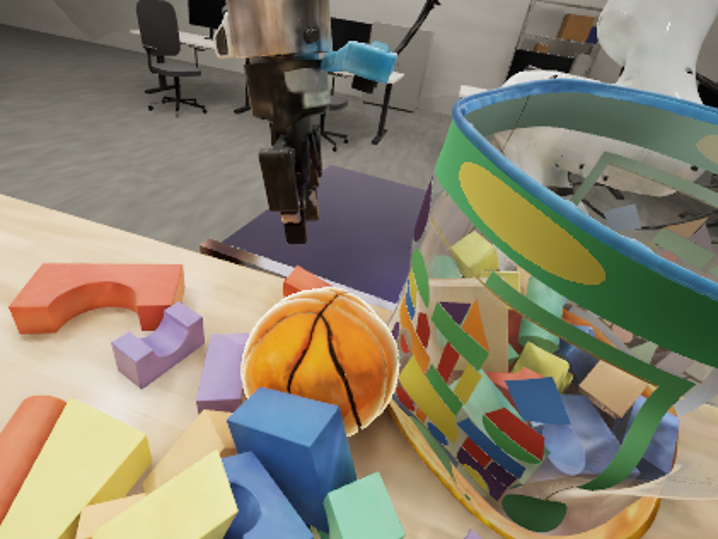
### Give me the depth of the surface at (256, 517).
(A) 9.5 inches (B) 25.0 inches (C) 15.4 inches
A

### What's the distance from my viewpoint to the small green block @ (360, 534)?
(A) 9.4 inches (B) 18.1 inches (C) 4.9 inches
A

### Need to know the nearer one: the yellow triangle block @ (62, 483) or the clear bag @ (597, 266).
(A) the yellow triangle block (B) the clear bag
B

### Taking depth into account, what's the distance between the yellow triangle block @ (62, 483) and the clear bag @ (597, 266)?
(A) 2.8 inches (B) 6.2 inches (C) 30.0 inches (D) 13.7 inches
D

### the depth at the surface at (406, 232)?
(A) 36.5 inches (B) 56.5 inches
A

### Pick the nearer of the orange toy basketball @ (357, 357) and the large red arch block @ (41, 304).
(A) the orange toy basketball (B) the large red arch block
A

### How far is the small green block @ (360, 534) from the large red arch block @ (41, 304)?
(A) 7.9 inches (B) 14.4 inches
B

